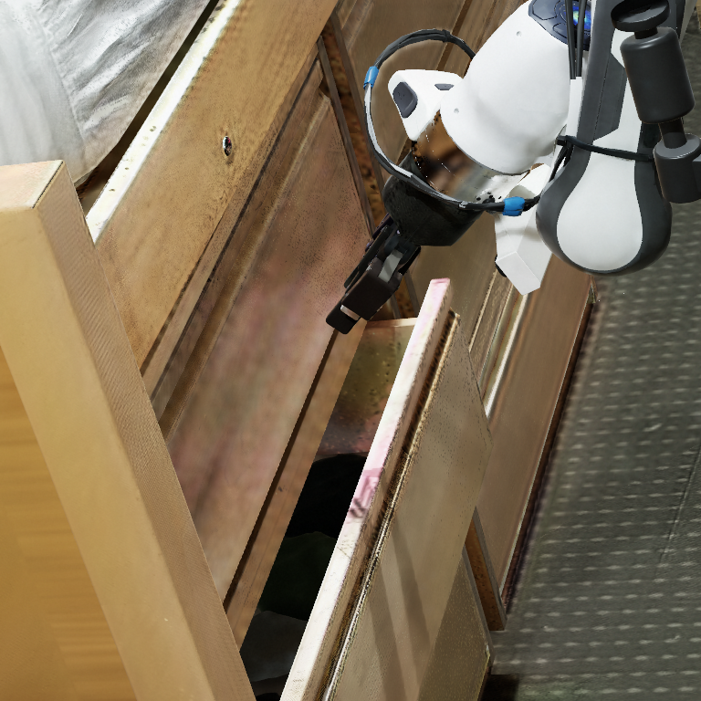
In camera coordinates, the point at (371, 31) has a depth of 8.6 feet.
The point at (197, 497) lies at roughly 6.8 feet from the camera.
The z-distance from the camera to the point at (624, 298) is 11.0 feet.
From the lens, the point at (67, 558) is about 6.3 feet away.
The point at (99, 279) lies at roughly 5.9 feet from the camera.
